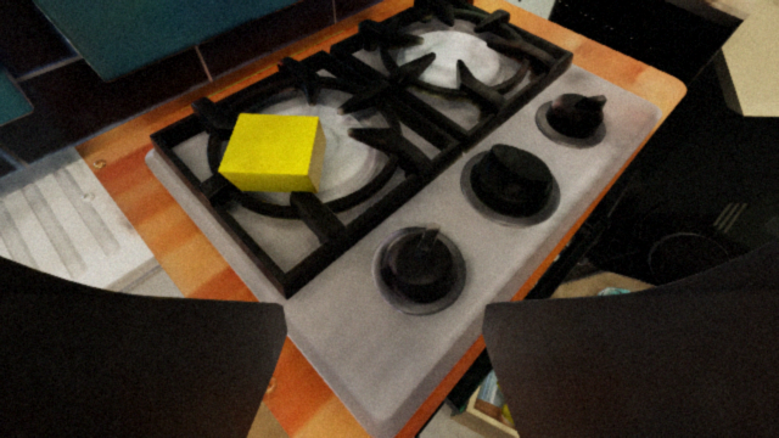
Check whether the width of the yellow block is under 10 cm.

yes

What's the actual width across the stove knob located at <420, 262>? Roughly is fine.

4 cm

